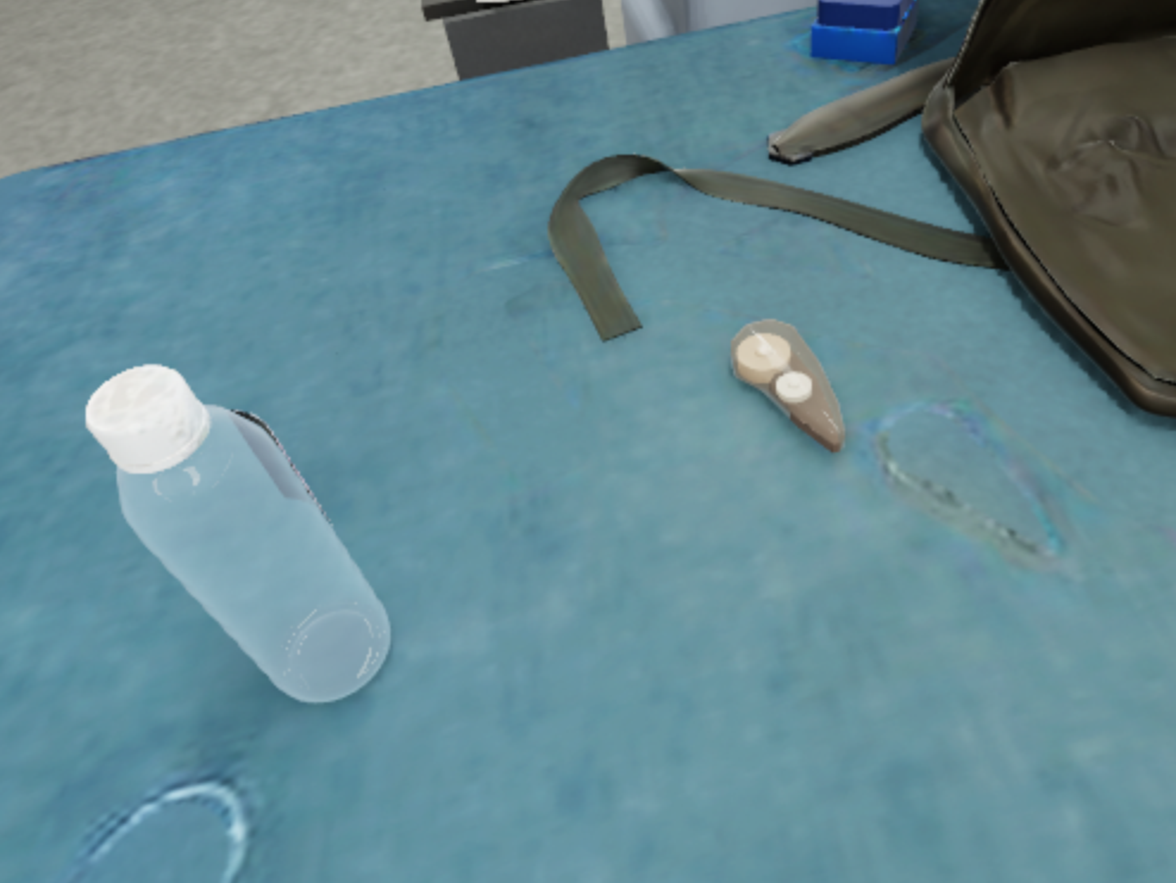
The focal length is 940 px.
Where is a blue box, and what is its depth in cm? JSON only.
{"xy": [853, 10], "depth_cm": 66.4}
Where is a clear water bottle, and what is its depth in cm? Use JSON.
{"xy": [246, 541], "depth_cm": 31.4}
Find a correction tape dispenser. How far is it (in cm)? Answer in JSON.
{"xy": [760, 348], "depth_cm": 48.6}
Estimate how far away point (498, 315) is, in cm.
55.2
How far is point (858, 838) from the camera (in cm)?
33.9
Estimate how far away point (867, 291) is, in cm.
52.7
